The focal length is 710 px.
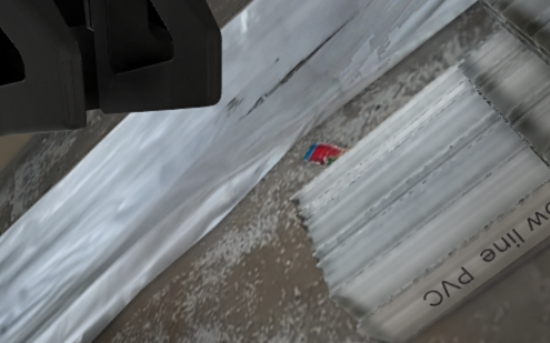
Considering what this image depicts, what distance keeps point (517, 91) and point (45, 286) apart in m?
0.59

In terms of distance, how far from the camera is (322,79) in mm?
654

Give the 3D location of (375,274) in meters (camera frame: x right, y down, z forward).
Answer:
(0.057, 0.059, 0.403)

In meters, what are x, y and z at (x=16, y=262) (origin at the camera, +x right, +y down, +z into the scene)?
(-0.320, 0.113, 0.882)

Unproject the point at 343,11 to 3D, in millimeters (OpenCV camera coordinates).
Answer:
(68, -157, 701)

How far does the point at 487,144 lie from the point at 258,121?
0.32 metres

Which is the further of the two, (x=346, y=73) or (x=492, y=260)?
(x=346, y=73)

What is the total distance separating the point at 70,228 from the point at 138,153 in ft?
0.39

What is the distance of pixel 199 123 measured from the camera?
0.78m

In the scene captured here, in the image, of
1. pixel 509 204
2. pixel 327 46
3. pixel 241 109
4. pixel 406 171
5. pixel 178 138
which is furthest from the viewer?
pixel 178 138

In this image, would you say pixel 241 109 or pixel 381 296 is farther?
pixel 241 109

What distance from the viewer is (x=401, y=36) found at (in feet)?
1.99

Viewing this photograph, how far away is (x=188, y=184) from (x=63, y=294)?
18.4 centimetres

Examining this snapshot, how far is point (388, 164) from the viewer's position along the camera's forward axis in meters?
0.45

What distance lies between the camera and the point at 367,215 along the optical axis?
16.78 inches

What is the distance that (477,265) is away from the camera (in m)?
0.41

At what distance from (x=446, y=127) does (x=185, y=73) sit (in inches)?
12.42

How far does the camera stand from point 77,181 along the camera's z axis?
902 millimetres

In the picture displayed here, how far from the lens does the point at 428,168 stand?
0.41 metres

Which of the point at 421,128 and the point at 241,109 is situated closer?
the point at 421,128

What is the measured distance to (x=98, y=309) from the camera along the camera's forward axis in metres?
0.69

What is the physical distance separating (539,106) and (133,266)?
1.471ft

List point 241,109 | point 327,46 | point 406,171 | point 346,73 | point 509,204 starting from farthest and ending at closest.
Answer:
point 241,109 → point 327,46 → point 346,73 → point 406,171 → point 509,204
